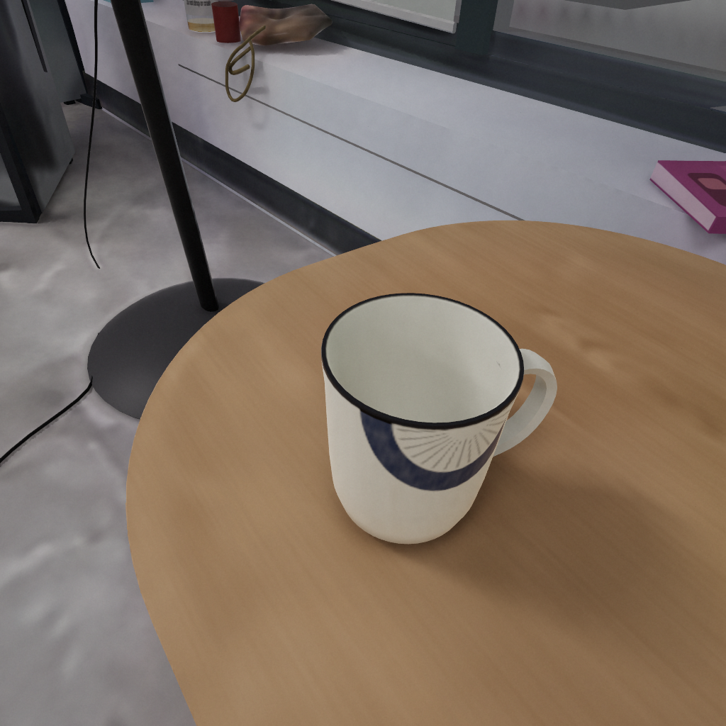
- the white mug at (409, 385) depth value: 10.6 inches
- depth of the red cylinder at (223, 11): 50.6 inches
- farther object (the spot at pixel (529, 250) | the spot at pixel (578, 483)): the spot at pixel (529, 250)
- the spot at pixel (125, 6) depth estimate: 24.7 inches
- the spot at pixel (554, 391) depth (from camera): 9.4 inches
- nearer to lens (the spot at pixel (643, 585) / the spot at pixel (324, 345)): the spot at pixel (324, 345)
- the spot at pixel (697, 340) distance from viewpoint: 15.0 inches
